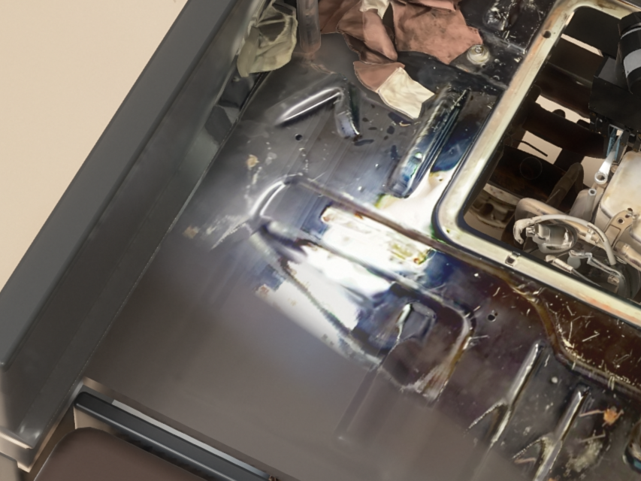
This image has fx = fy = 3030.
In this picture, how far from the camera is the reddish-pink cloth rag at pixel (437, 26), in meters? 4.52 metres
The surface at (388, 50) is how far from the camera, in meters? 4.47 metres
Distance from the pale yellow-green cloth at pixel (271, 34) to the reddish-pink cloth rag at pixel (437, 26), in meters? 0.29 metres
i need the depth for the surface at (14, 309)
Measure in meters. 3.93 metres
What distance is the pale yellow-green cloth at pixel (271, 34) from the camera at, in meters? 4.36 metres
